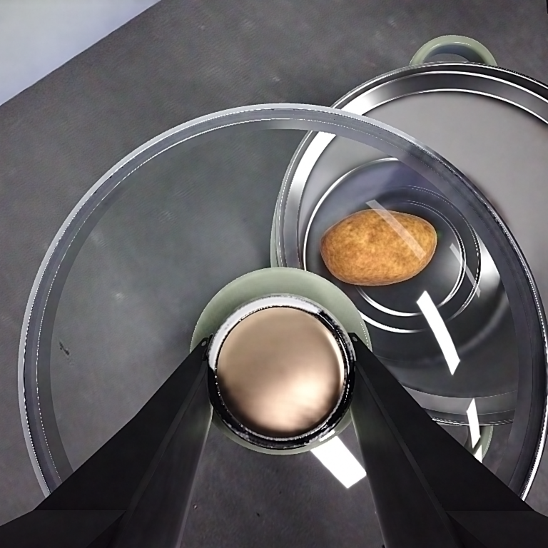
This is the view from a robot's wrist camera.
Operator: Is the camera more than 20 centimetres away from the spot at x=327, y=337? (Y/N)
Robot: N
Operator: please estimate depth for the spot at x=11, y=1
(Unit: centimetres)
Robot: 31.2 centimetres
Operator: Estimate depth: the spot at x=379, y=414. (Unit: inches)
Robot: 3.2 inches
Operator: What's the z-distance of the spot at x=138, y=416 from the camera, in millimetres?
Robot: 79 millimetres
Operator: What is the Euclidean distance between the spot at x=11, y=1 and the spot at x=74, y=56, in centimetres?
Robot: 7.8 centimetres
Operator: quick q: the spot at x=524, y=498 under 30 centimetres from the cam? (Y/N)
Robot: Y
